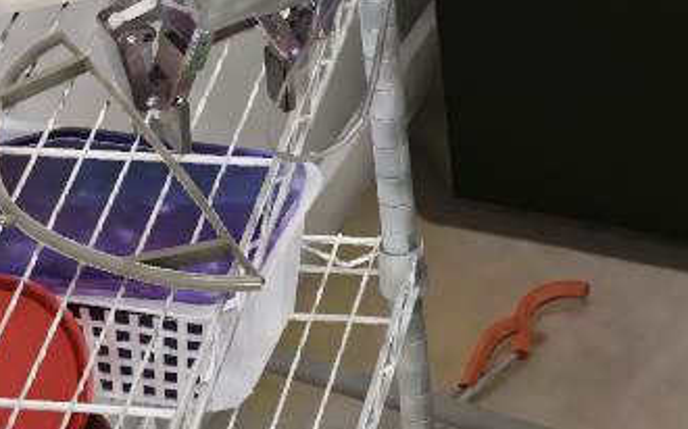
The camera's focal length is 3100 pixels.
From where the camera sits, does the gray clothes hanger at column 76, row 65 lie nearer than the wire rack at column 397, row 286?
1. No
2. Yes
2
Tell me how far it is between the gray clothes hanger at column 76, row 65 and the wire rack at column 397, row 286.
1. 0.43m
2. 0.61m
1
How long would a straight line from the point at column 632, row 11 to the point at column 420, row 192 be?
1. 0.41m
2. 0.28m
1
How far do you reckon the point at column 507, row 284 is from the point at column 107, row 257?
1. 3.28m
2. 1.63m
2
